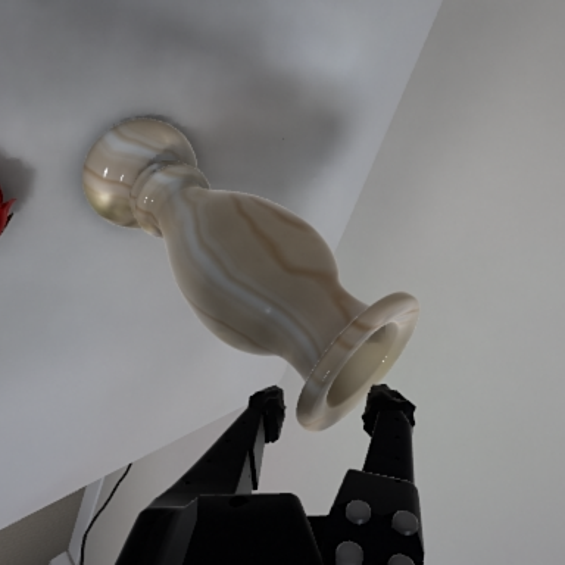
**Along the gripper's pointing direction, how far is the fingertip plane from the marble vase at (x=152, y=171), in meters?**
Approx. 0.098 meters.

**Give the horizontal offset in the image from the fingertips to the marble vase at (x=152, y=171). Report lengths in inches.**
3.9 inches left.

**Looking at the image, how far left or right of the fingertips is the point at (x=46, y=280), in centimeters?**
18.1 centimeters left.

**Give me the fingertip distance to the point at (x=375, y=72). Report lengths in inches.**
Approx. 12.7 inches.

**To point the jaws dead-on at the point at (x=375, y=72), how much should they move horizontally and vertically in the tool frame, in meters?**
0.051 meters right, 0.157 meters up.

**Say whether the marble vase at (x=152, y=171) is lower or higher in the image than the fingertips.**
Higher.

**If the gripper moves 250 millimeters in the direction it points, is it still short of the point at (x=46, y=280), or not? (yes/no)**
No.

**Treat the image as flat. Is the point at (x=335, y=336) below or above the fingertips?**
Above.

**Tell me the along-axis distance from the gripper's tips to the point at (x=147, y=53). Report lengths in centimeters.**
Approx. 11.7 centimeters.

